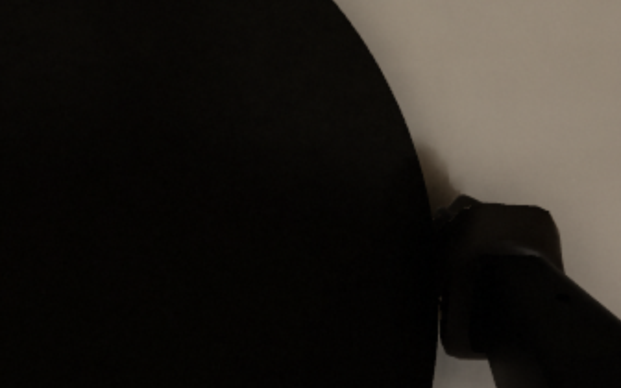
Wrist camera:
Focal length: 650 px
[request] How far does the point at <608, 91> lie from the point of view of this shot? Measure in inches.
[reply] 4.5 in
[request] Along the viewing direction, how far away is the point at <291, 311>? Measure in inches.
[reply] 3.5 in
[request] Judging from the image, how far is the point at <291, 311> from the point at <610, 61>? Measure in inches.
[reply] 2.9 in
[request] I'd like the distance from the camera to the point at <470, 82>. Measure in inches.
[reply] 4.2 in
